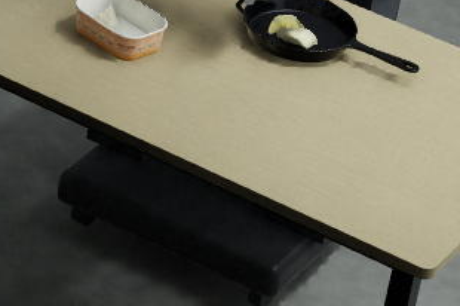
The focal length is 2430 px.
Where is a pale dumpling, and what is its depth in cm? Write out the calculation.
Position in the image: (307, 37)
Endpoints: (280, 29), (317, 43)
Span in pixels = √((317 − 280)² + (43 − 29)²) = 40 px
True span ≈ 7.3 cm
Distance from the camera = focal length × true span / span in pixels = 2430 × 7.3 / 40 = 443.5 cm
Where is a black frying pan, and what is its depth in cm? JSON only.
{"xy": [333, 37], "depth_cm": 452.3}
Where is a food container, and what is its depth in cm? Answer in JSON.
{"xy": [128, 40], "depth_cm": 434.5}
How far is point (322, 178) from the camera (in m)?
4.11
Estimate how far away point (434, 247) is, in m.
3.97
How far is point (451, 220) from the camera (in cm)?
404.7
